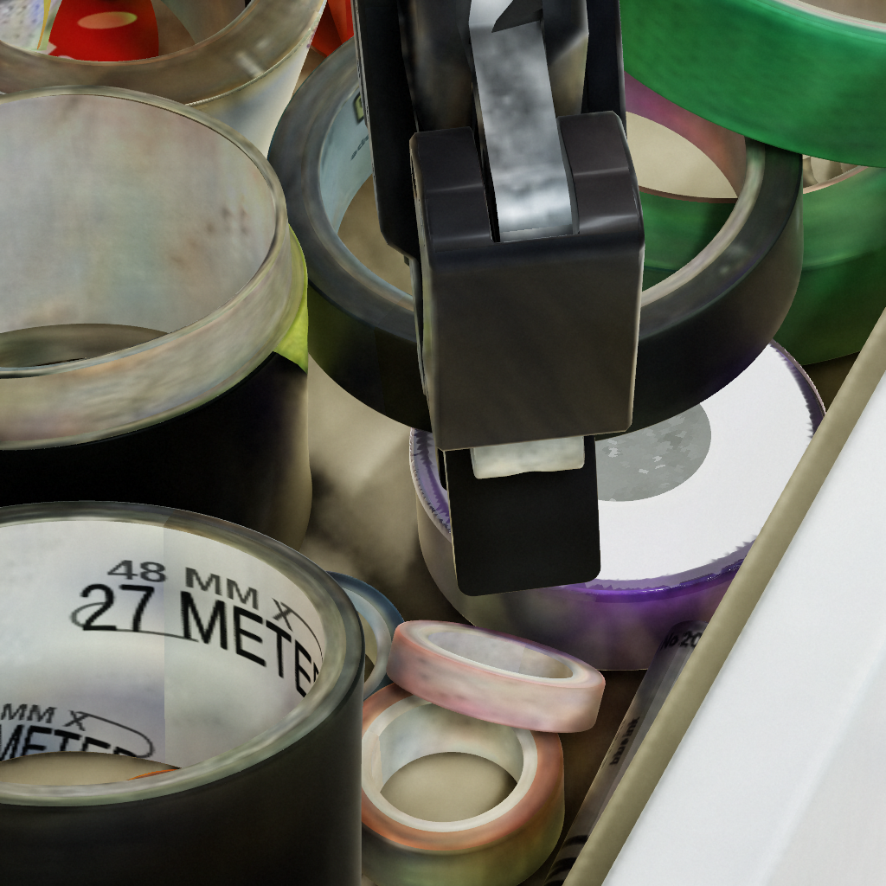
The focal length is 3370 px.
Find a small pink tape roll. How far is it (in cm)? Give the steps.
Pixel: (497, 659)
Edges: (390, 650), (600, 703)
Span in the image = √((600 - 390)² + (703 - 650)²) = 217 px
Physical span ≈ 3.5 cm
Distance from the camera = focal length × physical span / span in the image = 3370 × 3.5 / 217 = 54.4 cm
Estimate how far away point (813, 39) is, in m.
0.576
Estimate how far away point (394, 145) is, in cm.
45.7
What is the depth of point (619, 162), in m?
0.417
